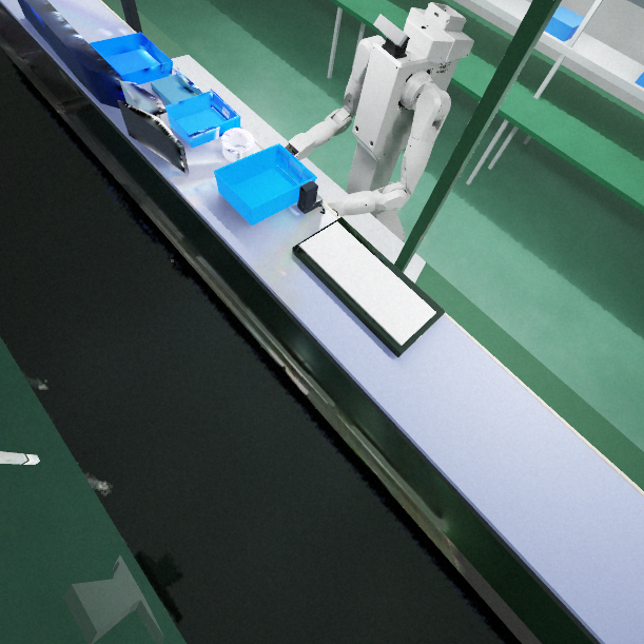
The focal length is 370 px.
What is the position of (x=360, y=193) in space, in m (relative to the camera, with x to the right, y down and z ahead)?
(0.185, -0.610, 1.712)

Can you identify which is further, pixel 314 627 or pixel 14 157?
pixel 14 157

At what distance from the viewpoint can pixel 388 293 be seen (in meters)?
1.287

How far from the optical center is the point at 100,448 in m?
1.361

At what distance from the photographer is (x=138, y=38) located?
1.756 m

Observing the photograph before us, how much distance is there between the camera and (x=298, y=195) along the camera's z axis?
1444 millimetres

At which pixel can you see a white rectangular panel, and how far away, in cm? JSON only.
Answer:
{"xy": [379, 305], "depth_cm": 126.1}

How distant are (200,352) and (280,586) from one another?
0.858 meters

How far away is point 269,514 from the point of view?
134.3cm

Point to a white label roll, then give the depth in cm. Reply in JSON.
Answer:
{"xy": [236, 136], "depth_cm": 154.2}

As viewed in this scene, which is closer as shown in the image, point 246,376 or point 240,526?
point 240,526

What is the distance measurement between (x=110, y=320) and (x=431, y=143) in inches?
61.58

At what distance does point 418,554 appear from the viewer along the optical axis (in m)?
1.352

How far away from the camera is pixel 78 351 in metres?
1.496

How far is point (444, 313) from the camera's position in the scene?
51.06 inches

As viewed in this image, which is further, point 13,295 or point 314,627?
point 13,295

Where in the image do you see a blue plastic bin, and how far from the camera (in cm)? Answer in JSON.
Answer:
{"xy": [257, 187], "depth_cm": 148.0}

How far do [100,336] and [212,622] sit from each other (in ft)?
3.481

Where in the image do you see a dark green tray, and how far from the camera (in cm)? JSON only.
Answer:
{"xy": [344, 298], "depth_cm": 126.7}

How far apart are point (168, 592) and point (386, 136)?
1.940m

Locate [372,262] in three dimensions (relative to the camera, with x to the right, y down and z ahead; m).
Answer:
(0.185, -0.218, 1.338)
